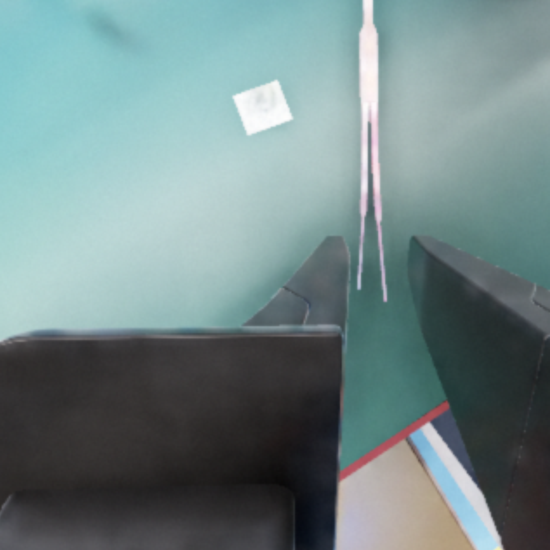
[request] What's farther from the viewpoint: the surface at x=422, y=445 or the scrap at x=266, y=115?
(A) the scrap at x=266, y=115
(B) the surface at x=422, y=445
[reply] B
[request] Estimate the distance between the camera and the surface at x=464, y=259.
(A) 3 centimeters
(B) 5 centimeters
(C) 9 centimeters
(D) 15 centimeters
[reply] C
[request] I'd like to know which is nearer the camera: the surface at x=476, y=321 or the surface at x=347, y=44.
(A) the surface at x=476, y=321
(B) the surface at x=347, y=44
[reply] A
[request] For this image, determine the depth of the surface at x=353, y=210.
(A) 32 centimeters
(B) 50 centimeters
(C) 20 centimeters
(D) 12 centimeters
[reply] D
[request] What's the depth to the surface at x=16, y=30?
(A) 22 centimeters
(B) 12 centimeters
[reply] B
